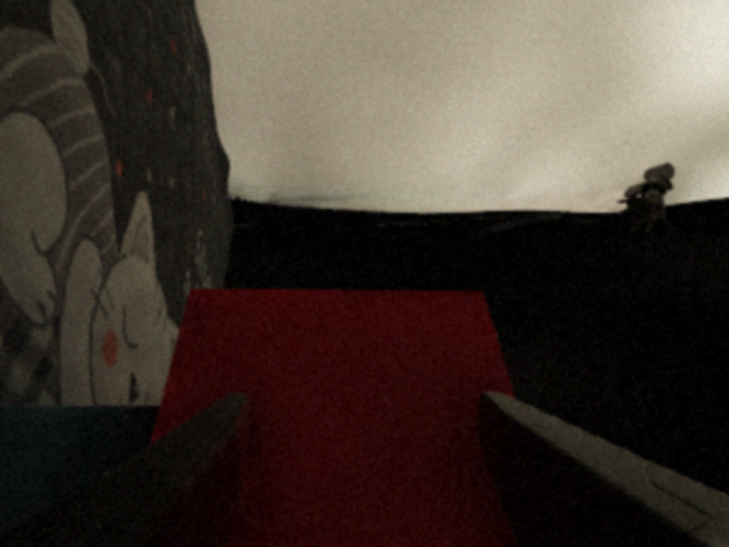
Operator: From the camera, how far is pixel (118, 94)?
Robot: 0.237 m
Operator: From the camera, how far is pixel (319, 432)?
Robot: 0.125 m
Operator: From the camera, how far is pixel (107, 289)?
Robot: 0.225 m
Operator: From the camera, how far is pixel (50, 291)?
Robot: 0.174 m
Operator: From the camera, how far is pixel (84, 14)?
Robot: 0.198 m
